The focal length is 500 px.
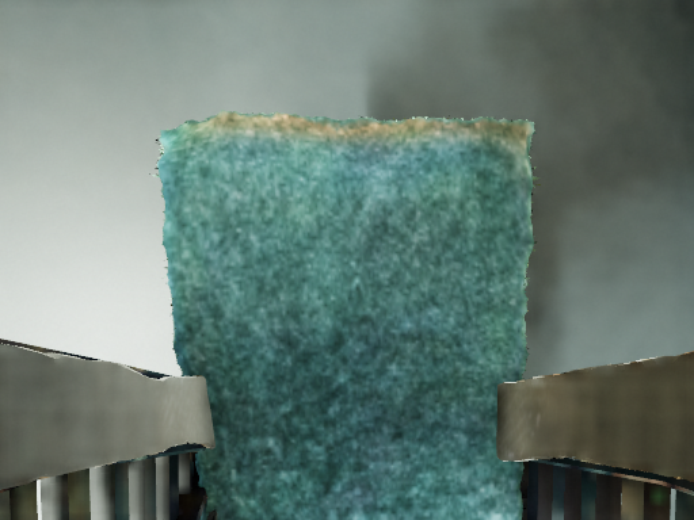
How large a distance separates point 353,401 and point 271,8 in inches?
5.63

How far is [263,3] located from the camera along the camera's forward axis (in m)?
0.17

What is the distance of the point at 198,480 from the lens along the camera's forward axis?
0.239ft

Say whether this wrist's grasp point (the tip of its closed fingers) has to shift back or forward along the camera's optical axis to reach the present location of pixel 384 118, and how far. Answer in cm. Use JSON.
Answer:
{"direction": "forward", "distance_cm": 7.7}

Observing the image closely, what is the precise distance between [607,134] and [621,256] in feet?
0.13

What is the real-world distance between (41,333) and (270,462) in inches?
4.91

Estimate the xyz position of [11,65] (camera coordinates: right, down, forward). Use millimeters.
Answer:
(-109, -63, 162)

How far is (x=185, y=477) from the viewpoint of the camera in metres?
0.07

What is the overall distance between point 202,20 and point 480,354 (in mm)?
148

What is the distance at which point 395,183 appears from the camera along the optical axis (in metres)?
0.07

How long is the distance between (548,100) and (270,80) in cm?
9.3

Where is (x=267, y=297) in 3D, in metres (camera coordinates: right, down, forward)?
(-0.011, 0.005, 0.066)

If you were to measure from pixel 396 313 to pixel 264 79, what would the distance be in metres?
0.12

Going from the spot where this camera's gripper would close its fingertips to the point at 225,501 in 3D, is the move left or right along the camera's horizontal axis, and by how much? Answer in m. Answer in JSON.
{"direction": "left", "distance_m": 0.018}

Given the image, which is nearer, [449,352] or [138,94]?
[449,352]

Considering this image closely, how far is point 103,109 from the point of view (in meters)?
0.16

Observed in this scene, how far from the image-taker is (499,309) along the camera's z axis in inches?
2.66

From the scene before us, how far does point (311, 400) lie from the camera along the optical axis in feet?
0.23

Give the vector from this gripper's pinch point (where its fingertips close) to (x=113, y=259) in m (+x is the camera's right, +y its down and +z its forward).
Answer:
(-0.077, -0.030, 0.074)

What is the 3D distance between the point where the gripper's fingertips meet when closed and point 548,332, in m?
0.10

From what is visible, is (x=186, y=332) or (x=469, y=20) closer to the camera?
(x=186, y=332)

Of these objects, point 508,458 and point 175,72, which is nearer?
point 508,458

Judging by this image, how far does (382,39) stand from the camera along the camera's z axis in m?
0.17

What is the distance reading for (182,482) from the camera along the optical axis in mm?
72

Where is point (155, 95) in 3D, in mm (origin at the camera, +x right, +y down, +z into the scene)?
(-63, -54, 163)
